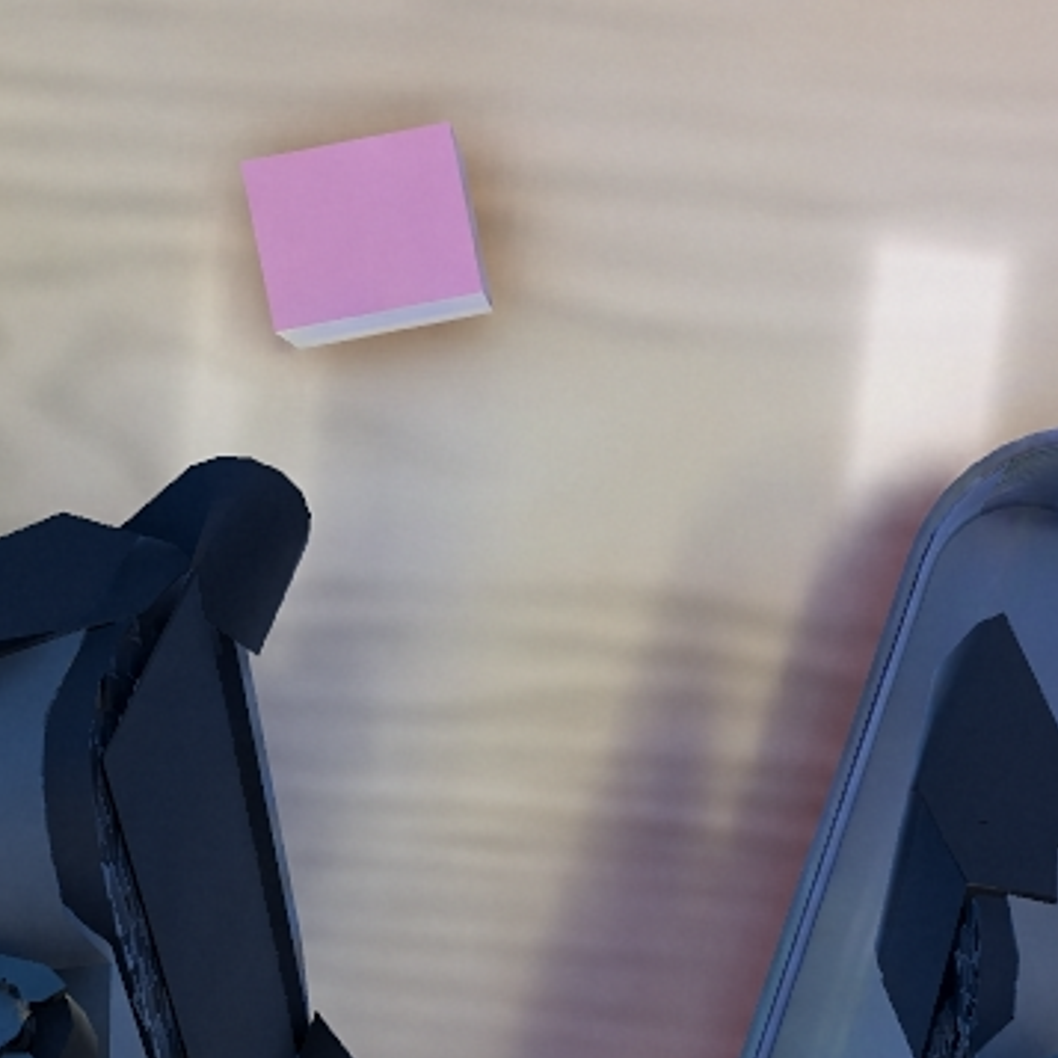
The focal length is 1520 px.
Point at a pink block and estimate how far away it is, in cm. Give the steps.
Position in the image: (354, 244)
Opposite edges: (261, 257), (473, 216)
Span in the image = sqrt((473 - 261)^2 + (257 - 216)^2) = 216 px
Actual span: about 3.0 cm
Depth = focal length * actual span / span in the image = 1520 * 3.0 / 216 = 21.1 cm
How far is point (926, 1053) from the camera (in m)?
0.12
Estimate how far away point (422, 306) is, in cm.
21.3
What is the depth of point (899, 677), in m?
0.23
